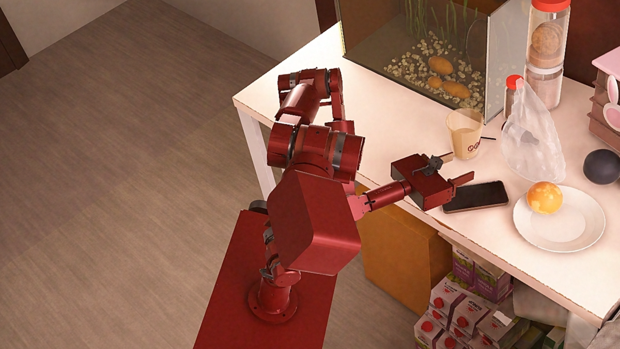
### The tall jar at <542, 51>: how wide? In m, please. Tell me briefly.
Close to 0.09 meters.

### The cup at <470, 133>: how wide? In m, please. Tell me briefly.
Close to 0.08 meters.

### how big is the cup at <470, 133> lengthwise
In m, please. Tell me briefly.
I make the cup at <470, 133> about 0.13 meters.

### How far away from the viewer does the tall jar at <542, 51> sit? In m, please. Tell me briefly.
1.67 meters.

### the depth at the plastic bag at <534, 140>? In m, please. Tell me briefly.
Looks like 1.60 meters.

